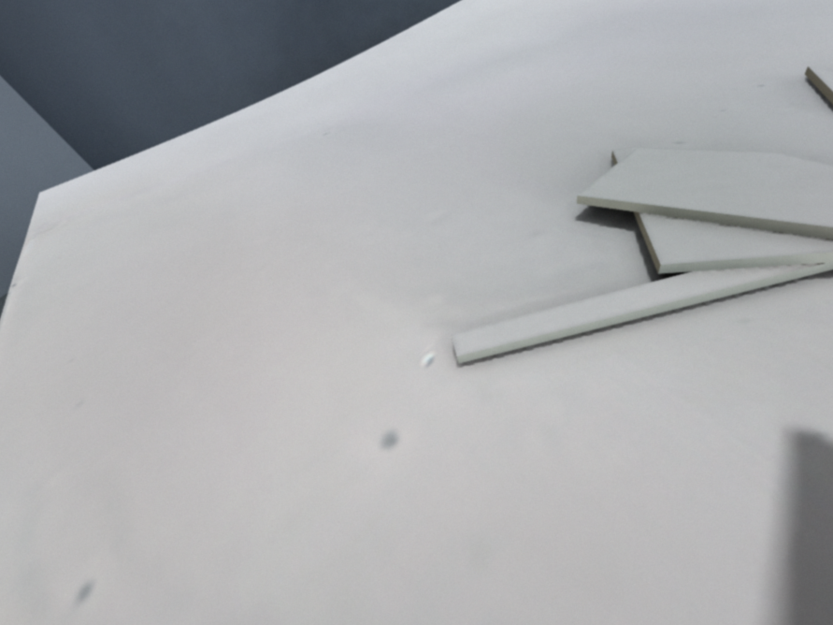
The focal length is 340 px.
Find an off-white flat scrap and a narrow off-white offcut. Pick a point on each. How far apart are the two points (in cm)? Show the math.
Off-white flat scrap: pixel (821, 210), depth ≈ 6.9 cm
Narrow off-white offcut: pixel (514, 332), depth ≈ 7.2 cm
Gap across the image ≈ 6.7 cm
Depth gap = 7.2 − 6.9 = 0.3 cm
Total distance = √(gap across the image² + depth gap²) = √(6.7² + 0.3²) = 6.7 cm
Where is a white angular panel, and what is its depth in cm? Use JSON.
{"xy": [674, 250], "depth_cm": 7.5}
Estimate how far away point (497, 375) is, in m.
0.07
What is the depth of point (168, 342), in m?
0.11
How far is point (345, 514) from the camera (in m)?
0.06
